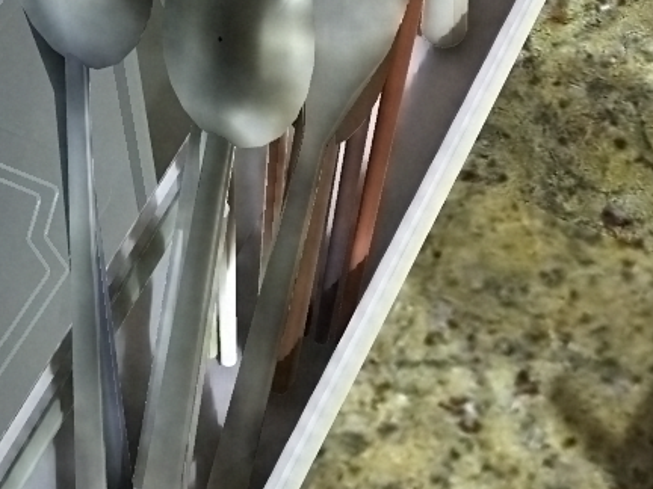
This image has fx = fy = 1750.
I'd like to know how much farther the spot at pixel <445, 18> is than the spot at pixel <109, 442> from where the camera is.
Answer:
0.092 m
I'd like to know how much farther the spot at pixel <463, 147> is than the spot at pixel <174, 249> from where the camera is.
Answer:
0.077 m
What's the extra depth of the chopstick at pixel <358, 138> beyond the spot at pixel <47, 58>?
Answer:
0.058 m
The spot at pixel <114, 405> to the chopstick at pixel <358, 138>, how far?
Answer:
0.086 m
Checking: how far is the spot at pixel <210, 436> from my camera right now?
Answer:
0.443 m
